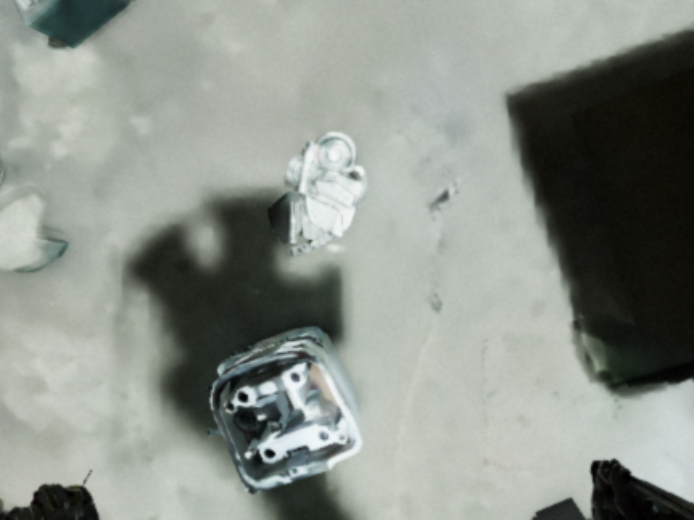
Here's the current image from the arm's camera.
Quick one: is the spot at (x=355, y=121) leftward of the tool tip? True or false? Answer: false
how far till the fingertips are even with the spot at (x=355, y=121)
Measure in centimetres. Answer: Something like 42.2 cm.
